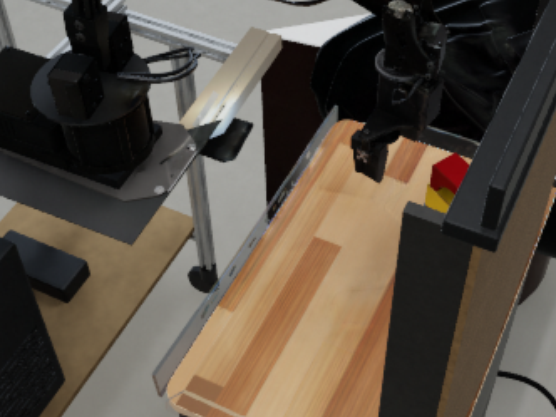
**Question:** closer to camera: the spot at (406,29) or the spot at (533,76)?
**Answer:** the spot at (533,76)

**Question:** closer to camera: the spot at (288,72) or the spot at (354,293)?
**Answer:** the spot at (354,293)

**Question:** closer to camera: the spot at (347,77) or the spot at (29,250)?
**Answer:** the spot at (347,77)

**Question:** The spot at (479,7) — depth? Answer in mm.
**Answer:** 1181 mm

